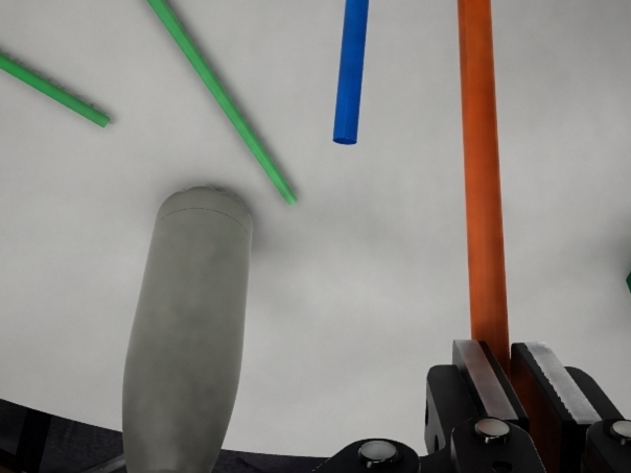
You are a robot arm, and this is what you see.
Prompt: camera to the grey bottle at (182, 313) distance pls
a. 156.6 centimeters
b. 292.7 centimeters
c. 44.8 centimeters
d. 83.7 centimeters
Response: c

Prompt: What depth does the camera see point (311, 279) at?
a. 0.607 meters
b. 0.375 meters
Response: a

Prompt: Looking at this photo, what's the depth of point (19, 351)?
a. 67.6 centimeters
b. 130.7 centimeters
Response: a

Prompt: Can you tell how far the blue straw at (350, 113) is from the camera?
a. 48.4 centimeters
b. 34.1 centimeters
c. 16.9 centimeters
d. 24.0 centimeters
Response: d

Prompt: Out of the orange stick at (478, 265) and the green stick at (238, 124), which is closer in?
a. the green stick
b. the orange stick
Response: b

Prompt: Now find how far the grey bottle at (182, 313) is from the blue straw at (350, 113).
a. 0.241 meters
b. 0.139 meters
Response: a

